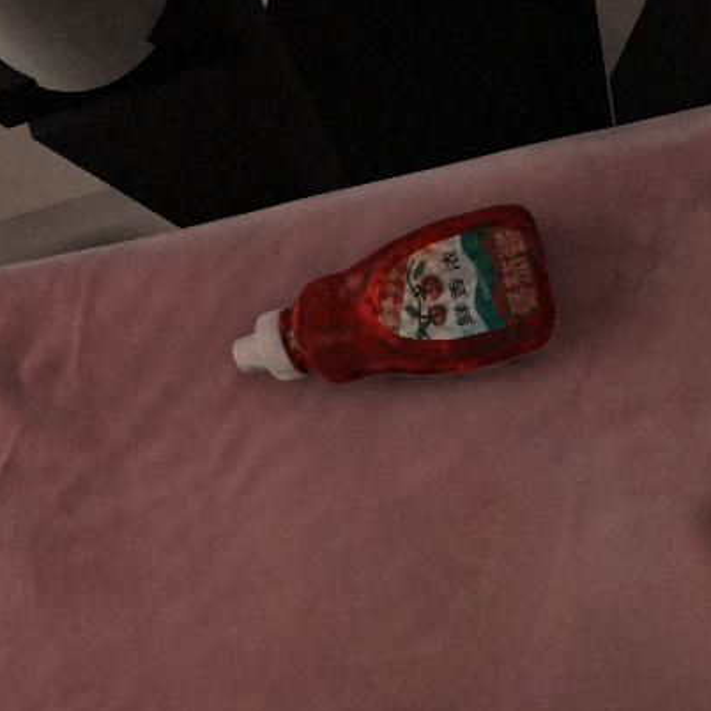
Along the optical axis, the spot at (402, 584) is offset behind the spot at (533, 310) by 3.5 cm.
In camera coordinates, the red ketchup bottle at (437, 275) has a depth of 21.4 cm.
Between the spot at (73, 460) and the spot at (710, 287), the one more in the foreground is the spot at (710, 287).
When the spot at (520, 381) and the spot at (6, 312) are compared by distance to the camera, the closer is the spot at (520, 381).
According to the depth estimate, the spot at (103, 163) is 36.9 cm from the camera.
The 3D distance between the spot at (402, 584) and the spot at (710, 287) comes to 25.0 cm.
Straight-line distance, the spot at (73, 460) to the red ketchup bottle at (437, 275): 27.9 cm.
